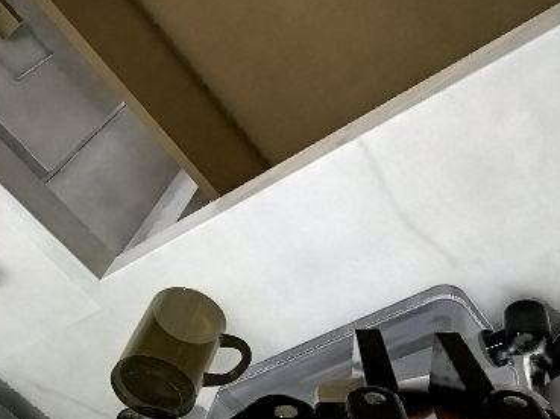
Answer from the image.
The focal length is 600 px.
what depth is the amber mug at (170, 375) at Depth: 44.8 cm.
In this picture, how far from the camera is pixel (518, 400)? About 12.2 cm from the camera.
how far is pixel (90, 395) from the amber mug at (170, 375) in real life About 23.9 cm.
Judging by depth only, is pixel (459, 207) nearer to the viewer than pixel (143, 108)? Yes.
What's the camera's distance to pixel (446, 53)? Estimated at 56.4 cm.
